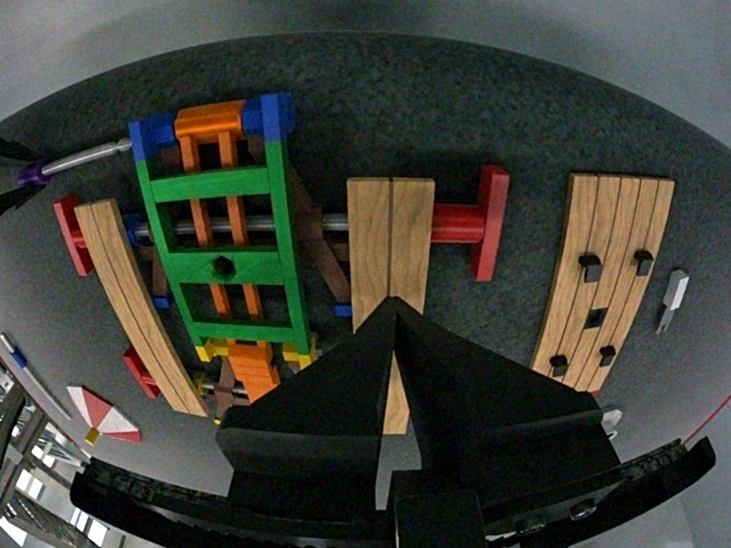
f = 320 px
1. Does the camera see the purple cylinder at (26, 177) at a greater distance than the pole at (12, 349)?
nope
2. Find the distance between the red t-shaped bar at (465, 219) and the camera. I need it in mm.
126 millimeters
3. Which is nearest the camera out of the table at (634, 212) and the bench at (153, 352)?
the table
4. The orange toy fork at (227, 128) — depth? I need it in mm.
107 millimeters
5. Give the 3D distance separating the table at (634, 212) and the surface at (652, 320). I need it in mm.
106 millimeters
6. Quick one: depth of the surface at (198, 26)? I need it in mm.
659 millimeters
7. What is the true 3D distance from the orange toy fork at (227, 128) to the red t-shaped bar at (465, 219)? I need it in mm.
101 millimeters
8. I want to know how far the surface at (198, 26) is from the purple cylinder at (26, 177). I need it in mm.
909 millimeters
